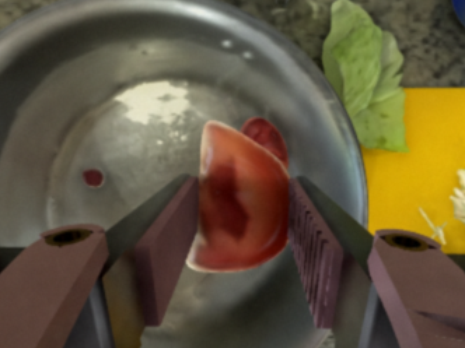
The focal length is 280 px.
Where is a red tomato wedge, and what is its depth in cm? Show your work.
Location: (248, 176)
Edge pixels: (234, 272), (251, 140)
Size in pixels = sqrt((251 - 234)^2 + (272 - 140)^2) = 133 px
Real size: about 4.8 cm
Depth = focal length * real size / size in pixels = 280 * 4.8 / 133 = 10.1 cm
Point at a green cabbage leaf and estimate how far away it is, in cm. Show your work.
Location: (366, 48)
Edge pixels: (348, 32), (394, 152)
Size in pixels = sqrt((394 - 348)^2 + (152 - 32)^2) = 129 px
Real size: about 11.0 cm
Depth = focal length * real size / size in pixels = 280 * 11.0 / 129 = 23.9 cm
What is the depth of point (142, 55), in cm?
20.5
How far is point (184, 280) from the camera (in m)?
0.28
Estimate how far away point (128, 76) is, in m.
0.23
